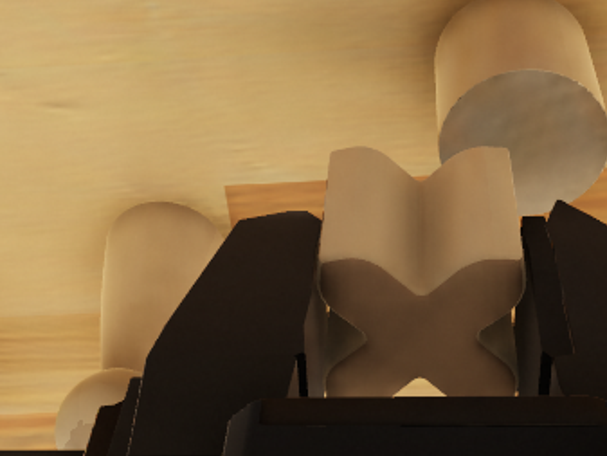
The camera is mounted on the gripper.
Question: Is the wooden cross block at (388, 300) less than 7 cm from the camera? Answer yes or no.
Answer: no

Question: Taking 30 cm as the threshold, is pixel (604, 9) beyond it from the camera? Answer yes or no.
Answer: no

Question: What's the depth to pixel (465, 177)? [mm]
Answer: 147 mm

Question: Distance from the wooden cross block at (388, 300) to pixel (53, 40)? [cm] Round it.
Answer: 11 cm

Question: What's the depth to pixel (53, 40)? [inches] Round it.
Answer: 8 in

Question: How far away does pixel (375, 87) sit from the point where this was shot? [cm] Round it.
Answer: 22 cm

